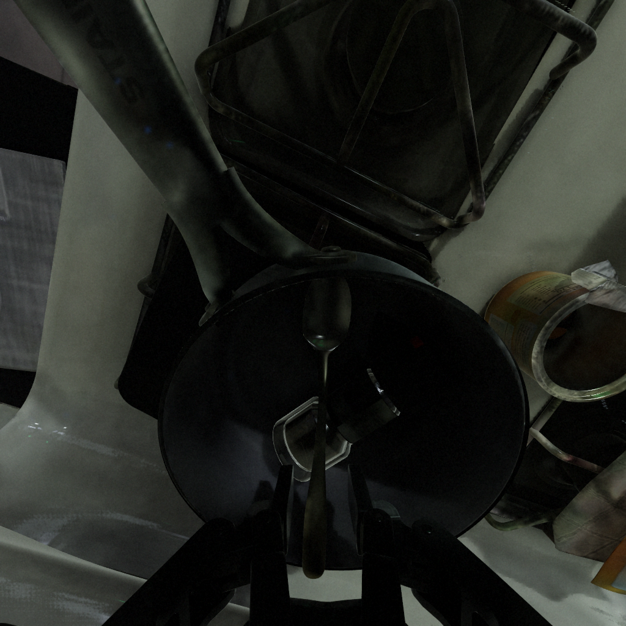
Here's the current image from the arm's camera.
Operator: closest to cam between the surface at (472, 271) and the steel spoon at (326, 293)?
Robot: steel spoon at (326, 293)
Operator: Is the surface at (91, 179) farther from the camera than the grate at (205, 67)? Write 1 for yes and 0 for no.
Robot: 1
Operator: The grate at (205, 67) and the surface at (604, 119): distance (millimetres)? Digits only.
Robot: 274
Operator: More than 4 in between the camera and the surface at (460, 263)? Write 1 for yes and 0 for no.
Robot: 1
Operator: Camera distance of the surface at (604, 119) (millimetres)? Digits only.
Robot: 204
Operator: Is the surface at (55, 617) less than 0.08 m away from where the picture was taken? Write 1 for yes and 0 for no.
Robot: 0
